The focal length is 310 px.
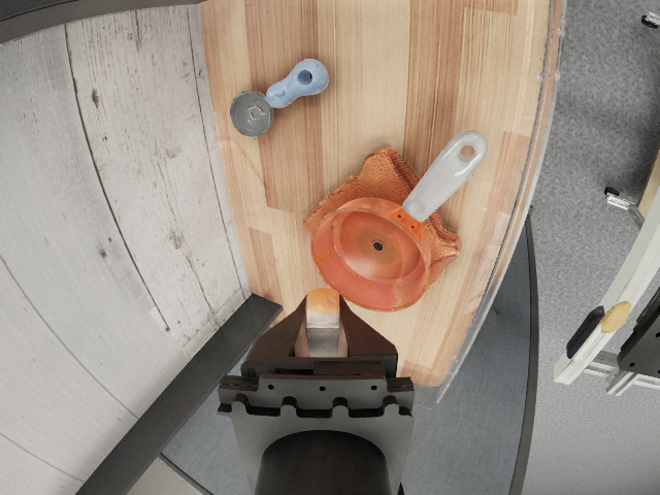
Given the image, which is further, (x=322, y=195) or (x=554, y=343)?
(x=554, y=343)

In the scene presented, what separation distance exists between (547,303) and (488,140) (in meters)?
0.926

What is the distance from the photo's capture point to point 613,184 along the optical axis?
21.49 inches

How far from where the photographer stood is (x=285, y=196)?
10.46 inches

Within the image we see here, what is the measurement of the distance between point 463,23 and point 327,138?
0.402 ft

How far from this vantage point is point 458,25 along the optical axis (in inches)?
5.21

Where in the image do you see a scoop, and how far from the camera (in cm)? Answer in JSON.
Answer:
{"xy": [255, 123], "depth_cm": 22.7}

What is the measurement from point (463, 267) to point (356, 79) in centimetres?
15.5

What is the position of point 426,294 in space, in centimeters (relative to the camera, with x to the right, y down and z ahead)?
(8.2, 4.0, 25.4)

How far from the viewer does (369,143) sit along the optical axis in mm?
203

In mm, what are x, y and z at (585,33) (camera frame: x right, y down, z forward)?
(559, -468, 402)

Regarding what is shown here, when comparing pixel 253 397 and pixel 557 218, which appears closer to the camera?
pixel 253 397

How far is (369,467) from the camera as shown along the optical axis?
3.77 inches

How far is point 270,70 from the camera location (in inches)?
7.92

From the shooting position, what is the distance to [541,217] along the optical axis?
0.701 meters

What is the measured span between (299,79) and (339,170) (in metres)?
0.074

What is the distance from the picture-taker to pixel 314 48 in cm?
17.8

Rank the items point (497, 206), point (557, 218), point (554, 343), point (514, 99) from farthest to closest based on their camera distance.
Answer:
point (554, 343) → point (557, 218) → point (497, 206) → point (514, 99)
